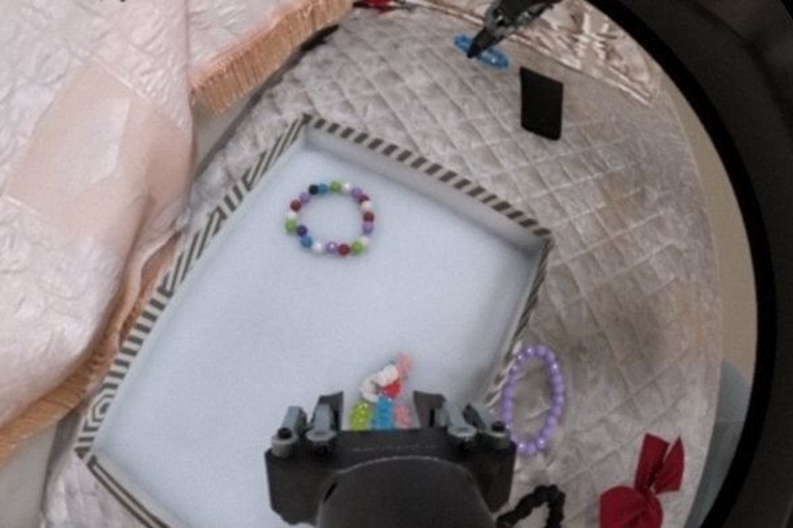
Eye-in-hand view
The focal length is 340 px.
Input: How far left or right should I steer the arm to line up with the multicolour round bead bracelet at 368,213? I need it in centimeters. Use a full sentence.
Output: The side-to-side move that centers the gripper on the multicolour round bead bracelet at 368,213 is 0.6 cm to the left.
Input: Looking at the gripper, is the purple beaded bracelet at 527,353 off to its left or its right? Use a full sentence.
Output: The lateral correction needed for the purple beaded bracelet at 527,353 is to the right.
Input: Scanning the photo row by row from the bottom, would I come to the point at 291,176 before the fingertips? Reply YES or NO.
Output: NO.
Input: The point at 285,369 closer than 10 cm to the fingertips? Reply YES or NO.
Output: YES.
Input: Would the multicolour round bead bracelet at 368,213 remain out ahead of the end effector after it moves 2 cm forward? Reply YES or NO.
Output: YES.
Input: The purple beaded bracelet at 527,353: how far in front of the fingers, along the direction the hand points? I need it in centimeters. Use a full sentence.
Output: Along the gripper's pointing direction, the purple beaded bracelet at 527,353 lies ahead of the fingertips by 0.5 cm.
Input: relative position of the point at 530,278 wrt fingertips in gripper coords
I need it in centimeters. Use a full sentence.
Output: Expressed in the hand's own frame, the displacement to the point at 530,278 is 12.0 cm to the right, 8.0 cm up and 1.7 cm forward.
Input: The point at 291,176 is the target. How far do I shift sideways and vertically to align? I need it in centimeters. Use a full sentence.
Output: Relative to where the gripper currently aims, the point at 291,176 lies 7.2 cm to the left and 17.1 cm up.
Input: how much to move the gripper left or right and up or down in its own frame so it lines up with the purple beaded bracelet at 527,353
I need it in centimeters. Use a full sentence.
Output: Aligning the claw with the purple beaded bracelet at 527,353 in the gripper frame takes 11.3 cm to the right and 2.4 cm up.
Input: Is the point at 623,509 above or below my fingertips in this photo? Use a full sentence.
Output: The point at 623,509 appears below the fingertips in the photo.
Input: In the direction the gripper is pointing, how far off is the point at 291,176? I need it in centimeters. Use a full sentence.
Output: The approach-axis offset between the TCP and the point at 291,176 is 5.5 cm.
